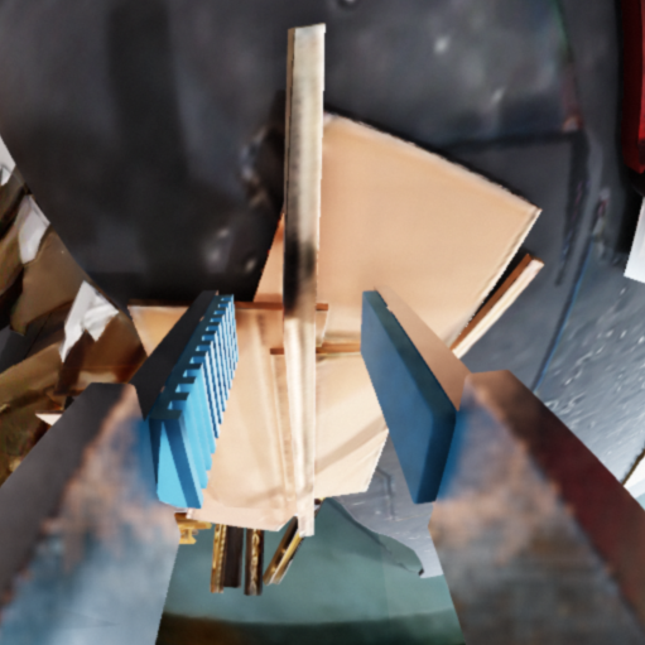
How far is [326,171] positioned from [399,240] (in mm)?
25

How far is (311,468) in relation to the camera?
0.15 metres

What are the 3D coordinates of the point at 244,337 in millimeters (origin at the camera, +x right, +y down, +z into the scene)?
(-21, 4, 103)

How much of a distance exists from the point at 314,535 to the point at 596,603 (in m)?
0.71

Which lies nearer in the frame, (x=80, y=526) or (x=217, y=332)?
(x=80, y=526)

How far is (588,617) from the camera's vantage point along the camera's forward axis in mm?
16

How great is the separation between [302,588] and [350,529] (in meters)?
0.14

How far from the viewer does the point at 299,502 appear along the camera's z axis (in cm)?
17.2

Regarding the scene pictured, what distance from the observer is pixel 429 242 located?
3.57 inches

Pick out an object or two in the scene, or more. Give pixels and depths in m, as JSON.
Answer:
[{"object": "thin stick", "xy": [303, 66], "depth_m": 0.052}]

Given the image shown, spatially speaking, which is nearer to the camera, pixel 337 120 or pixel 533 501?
pixel 533 501

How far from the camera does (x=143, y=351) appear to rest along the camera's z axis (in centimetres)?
24.9

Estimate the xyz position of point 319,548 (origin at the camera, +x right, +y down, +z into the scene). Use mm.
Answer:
(1, 405, 604)

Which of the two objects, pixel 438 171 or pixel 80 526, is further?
pixel 438 171

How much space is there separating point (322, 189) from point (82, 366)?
0.951 ft

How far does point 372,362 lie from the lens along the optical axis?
0.08m

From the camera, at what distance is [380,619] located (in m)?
0.48

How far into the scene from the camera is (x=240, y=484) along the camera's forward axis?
0.550 feet
